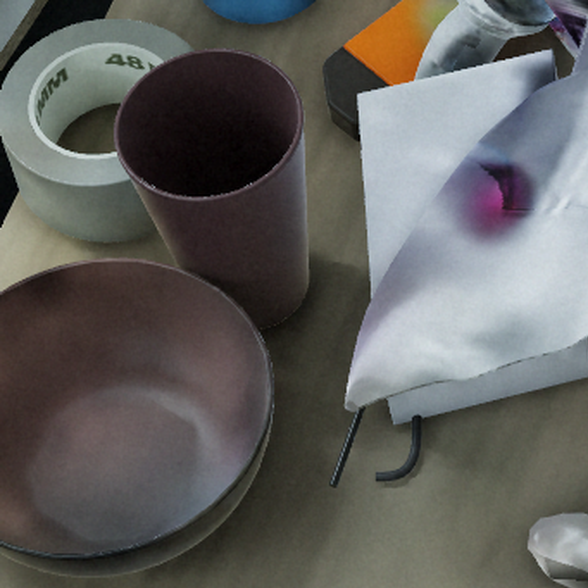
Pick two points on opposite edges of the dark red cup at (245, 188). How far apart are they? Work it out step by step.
Actual span ≈ 8.2 cm
Edges: (138, 192), (305, 186)
Span in pixels = √((305 - 138)² + (192 - 186)²) = 167 px
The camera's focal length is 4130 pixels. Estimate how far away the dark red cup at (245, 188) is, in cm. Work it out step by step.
Depth = focal length · actual span / span in pixels = 4130 · 8.2 / 167 = 202.8 cm
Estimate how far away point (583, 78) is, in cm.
201.3
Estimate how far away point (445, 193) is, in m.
1.99
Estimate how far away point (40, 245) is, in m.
2.09
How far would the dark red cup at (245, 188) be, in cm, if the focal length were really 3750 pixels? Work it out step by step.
Depth = focal length · actual span / span in pixels = 3750 · 8.2 / 167 = 184.1 cm
